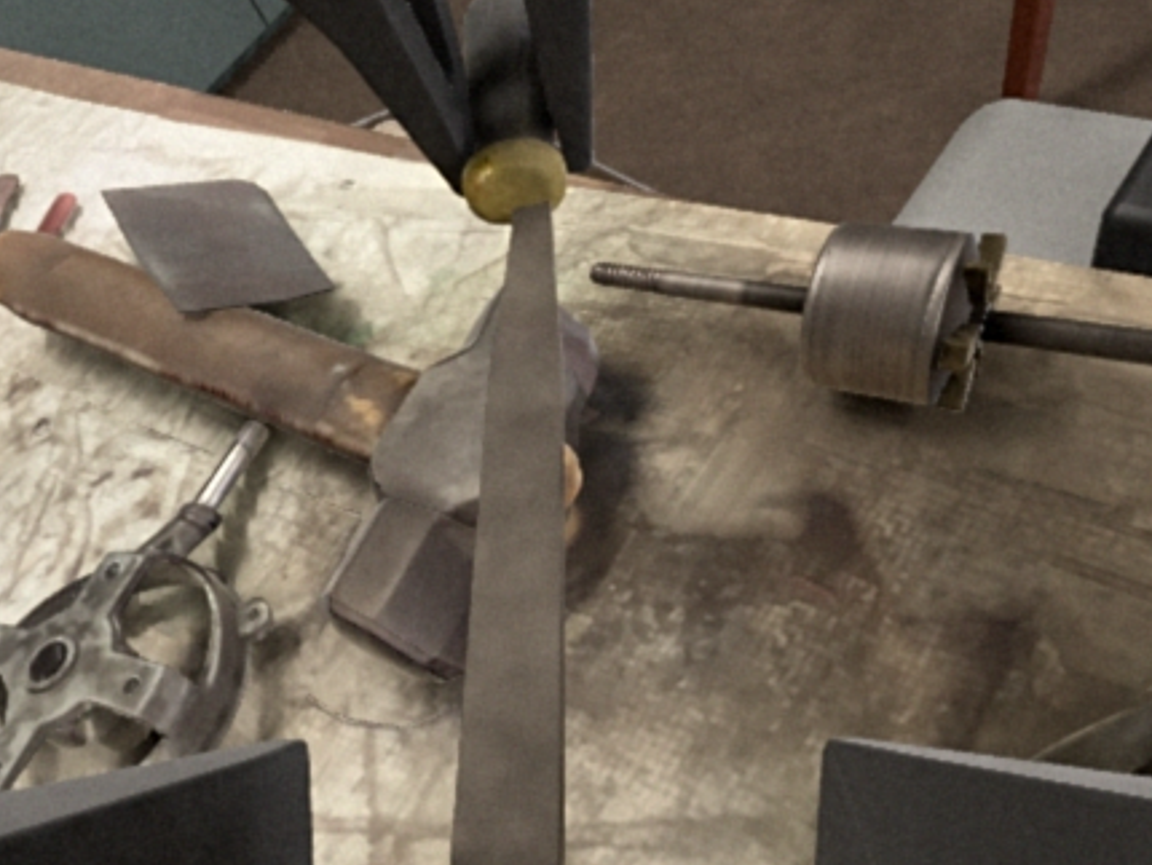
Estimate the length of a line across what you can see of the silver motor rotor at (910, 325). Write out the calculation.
Real size: about 4.1 cm
Edge pixels: (904, 401), (919, 227)
Apparent size = sqrt((919 - 904)^2 + (401 - 227)^2) = 175 px
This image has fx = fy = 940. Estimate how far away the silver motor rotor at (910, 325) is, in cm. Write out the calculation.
Depth = focal length * real size / apparent size = 940 * 4.1 / 175 = 22.0 cm
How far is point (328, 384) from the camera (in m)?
0.276
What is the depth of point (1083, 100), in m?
0.955
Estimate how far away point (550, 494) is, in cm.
9.8
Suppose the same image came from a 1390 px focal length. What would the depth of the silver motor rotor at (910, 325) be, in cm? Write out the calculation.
Depth = focal length * real size / apparent size = 1390 * 4.1 / 175 = 32.6 cm
